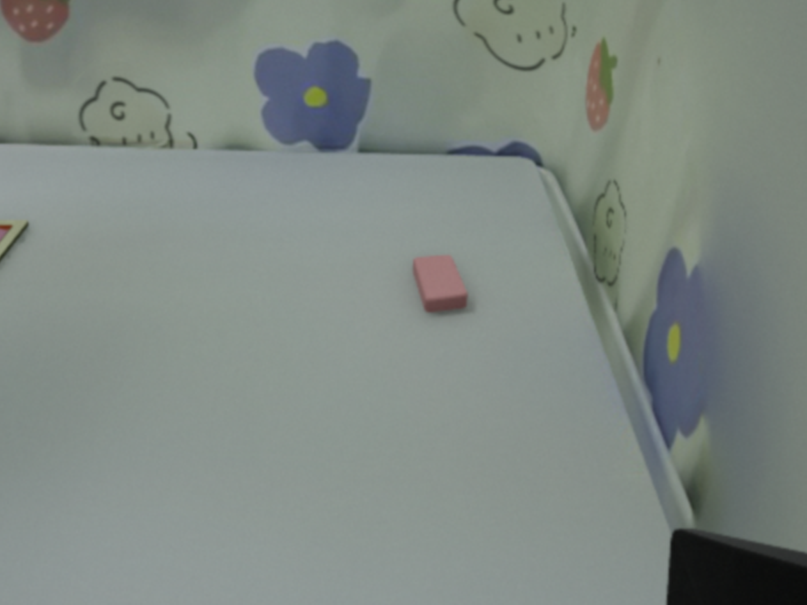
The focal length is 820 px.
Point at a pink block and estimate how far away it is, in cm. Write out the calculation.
Position in the image: (433, 291)
Opposite edges: (417, 285), (461, 280)
Size in pixels = sqrt((461 - 417)^2 + (285 - 280)^2) = 44 px
Actual size: about 3.3 cm
Distance = focal length * actual size / size in pixels = 820 * 3.3 / 44 = 61.5 cm
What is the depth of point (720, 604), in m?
0.09
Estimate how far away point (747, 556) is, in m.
0.08
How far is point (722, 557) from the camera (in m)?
0.08
